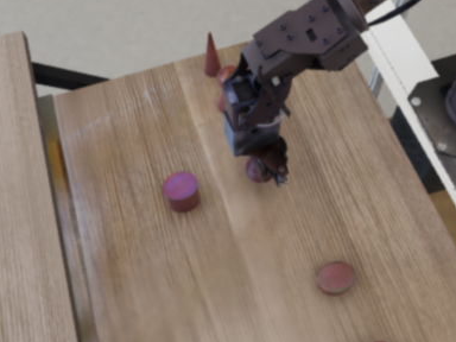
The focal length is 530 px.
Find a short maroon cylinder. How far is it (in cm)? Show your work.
Pixel: (331, 278)
Opposite edges: (317, 279), (354, 279)
Apparent span = 354 - 317 = 37 px
Real span ≈ 4.0 cm
Distance from the camera = focal length × real span / apparent span = 530 × 4.0 / 37 = 57.3 cm
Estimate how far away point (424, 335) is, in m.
0.56
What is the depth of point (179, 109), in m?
0.70
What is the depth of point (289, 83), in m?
0.43
